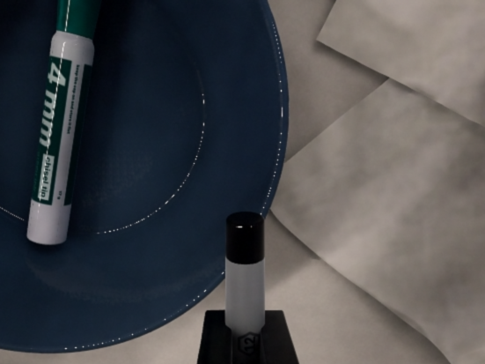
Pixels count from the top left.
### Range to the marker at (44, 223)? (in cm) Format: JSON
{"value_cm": 19.7}

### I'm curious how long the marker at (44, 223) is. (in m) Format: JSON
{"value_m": 0.092}

